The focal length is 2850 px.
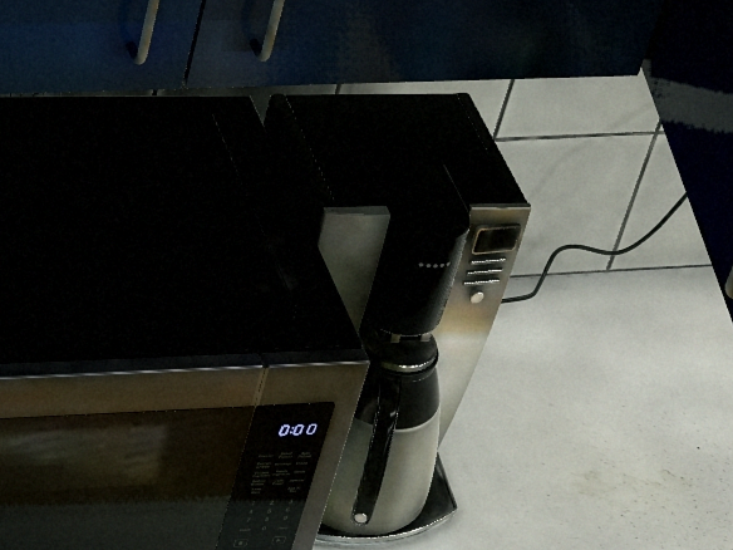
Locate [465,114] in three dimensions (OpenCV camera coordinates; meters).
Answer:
(0.098, -0.159, 2.831)

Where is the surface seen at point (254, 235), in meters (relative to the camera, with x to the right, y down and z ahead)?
(-0.104, -0.037, 2.656)

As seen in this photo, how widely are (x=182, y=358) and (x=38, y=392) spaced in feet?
0.436

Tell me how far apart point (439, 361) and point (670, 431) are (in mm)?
373

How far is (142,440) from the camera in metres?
2.530

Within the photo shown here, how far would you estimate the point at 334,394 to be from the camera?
257.0cm

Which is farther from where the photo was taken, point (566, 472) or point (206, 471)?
point (566, 472)

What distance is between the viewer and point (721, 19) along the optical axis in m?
2.403

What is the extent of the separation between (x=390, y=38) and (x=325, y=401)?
348mm

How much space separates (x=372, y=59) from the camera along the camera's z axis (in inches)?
96.32

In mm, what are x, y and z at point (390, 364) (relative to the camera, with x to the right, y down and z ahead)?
(24, 86, 2751)

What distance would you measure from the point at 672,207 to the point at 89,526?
868mm

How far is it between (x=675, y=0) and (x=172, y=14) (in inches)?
18.31

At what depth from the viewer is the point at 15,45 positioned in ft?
7.555

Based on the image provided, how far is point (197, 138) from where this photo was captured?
9.024 ft

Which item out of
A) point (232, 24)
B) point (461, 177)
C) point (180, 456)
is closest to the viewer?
point (232, 24)

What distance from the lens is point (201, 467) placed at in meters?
2.577

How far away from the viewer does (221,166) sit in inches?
107.30

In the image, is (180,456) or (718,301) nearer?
(180,456)

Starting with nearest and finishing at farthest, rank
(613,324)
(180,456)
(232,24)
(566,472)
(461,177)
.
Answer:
(232,24) → (180,456) → (461,177) → (566,472) → (613,324)

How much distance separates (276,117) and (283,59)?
359 mm

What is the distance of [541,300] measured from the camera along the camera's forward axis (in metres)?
3.225

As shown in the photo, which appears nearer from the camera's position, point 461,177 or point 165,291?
point 165,291
